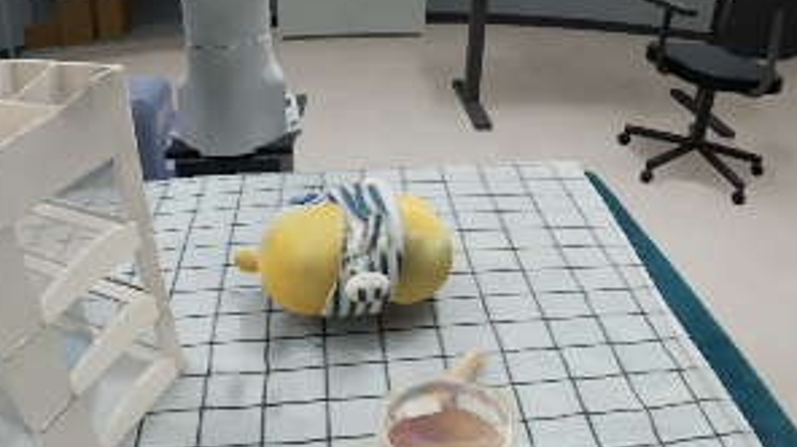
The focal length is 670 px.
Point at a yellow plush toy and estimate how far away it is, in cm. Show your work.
Position in the image: (332, 249)
Edges: (258, 274), (443, 226)
Span in the image = sqrt((443 - 258)^2 + (274 - 226)^2) = 191 px
Physical span: about 15.4 cm
Distance = focal length * physical span / span in the image = 670 * 15.4 / 191 = 54.0 cm
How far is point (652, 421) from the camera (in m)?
0.495
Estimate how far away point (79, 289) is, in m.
0.351
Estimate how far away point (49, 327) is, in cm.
33.5
